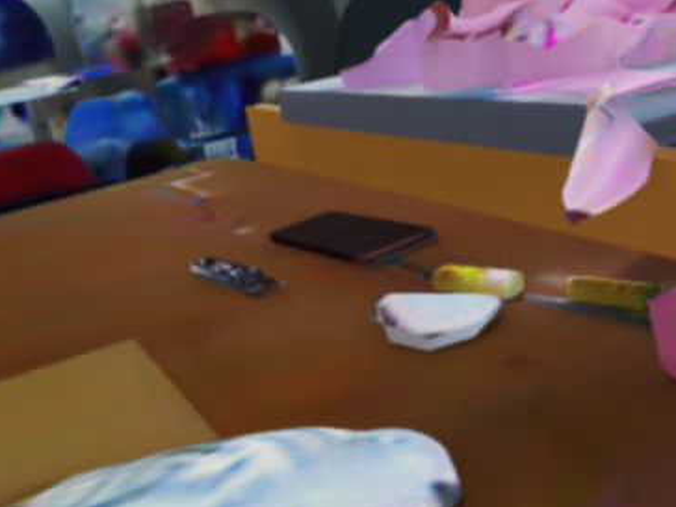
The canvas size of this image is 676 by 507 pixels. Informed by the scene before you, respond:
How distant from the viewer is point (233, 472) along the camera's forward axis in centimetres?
34.9

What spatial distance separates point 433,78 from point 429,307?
13.65 inches

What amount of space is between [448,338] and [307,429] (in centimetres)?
14.6

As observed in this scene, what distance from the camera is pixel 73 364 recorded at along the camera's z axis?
574 millimetres

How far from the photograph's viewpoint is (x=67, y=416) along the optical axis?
0.496 m

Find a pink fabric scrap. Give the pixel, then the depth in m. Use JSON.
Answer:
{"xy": [595, 186], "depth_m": 0.564}

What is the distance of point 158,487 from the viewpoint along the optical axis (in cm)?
34.9

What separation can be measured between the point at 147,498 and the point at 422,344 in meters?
0.205

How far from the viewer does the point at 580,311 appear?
51.4cm

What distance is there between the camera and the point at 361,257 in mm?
677

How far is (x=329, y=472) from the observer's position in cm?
35.0

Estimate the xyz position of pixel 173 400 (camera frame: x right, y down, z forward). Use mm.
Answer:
(-88, 79, 493)

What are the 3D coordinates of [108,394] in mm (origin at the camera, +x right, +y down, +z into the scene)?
(-129, 80, 517)

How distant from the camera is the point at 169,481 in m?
0.351
